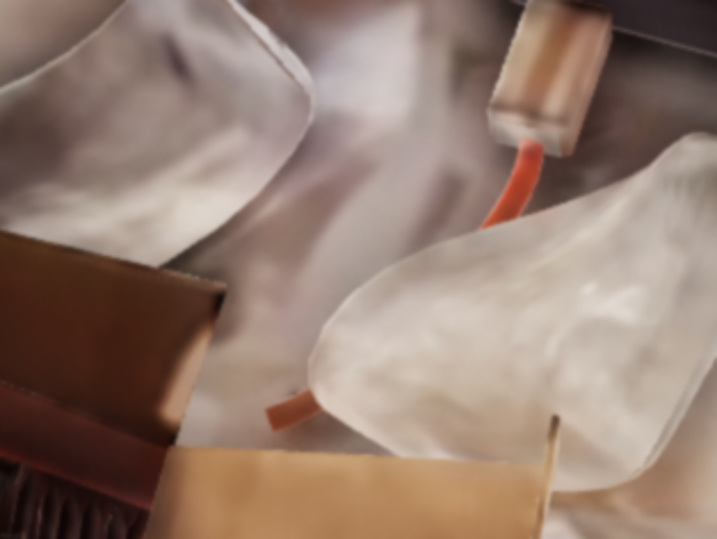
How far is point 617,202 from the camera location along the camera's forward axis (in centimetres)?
54.4

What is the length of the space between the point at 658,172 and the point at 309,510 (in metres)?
0.082

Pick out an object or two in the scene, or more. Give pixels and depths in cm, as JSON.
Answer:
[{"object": "translucent plastic bag", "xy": [473, 368], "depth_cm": 52.6}, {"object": "translucent plastic wrap", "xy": [163, 145], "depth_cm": 56.9}, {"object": "cable adapter", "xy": [553, 26], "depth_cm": 57.6}]

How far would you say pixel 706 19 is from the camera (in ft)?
1.868

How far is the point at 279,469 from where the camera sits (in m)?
0.509

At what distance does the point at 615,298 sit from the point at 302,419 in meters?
0.058

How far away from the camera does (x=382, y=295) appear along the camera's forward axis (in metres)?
0.536

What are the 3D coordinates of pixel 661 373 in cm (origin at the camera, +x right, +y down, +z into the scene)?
(4.4, 1.5, 51.8)

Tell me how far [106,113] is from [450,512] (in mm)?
109

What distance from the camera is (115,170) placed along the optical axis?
1.858 ft

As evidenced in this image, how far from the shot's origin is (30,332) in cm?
51.2

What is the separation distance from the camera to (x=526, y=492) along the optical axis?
1.629 ft

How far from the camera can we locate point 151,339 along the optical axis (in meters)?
0.509

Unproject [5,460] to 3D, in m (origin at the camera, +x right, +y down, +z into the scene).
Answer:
(-0.054, 0.029, 0.534)
